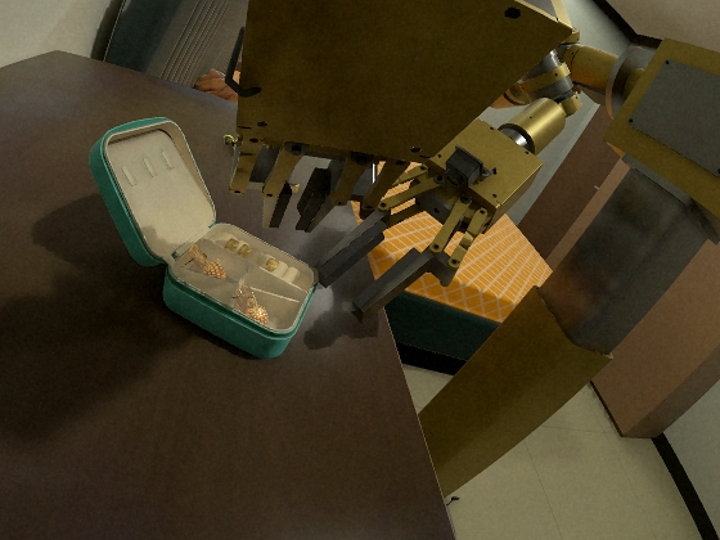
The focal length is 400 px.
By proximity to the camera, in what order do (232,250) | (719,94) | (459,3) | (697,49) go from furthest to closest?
(697,49), (719,94), (232,250), (459,3)

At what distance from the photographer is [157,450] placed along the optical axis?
173 mm

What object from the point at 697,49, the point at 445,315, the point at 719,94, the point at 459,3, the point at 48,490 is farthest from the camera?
the point at 445,315

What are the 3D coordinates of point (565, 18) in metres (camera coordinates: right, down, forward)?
(0.055, -0.069, 0.084)

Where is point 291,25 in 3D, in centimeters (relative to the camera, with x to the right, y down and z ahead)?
(-1.8, -6.4, 9.1)

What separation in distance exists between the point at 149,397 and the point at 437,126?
0.654ft

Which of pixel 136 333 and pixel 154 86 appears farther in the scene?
pixel 154 86

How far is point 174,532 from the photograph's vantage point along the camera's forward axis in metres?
0.144

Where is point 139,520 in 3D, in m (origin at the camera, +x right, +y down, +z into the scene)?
(-0.102, 0.114, 0.140)

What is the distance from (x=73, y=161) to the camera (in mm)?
322

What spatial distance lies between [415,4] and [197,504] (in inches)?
8.55

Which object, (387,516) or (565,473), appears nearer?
(387,516)

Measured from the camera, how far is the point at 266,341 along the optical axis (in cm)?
24.9

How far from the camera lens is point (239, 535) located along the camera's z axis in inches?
6.26

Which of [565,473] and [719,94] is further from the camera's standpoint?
[565,473]

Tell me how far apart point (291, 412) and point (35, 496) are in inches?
6.26

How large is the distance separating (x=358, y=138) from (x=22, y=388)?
0.689 ft

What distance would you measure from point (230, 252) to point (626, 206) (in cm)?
59.6

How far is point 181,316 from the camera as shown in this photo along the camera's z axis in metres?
0.254

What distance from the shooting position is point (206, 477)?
0.577ft

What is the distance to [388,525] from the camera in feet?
0.656

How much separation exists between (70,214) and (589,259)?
2.308 ft

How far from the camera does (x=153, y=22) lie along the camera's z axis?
0.673 m
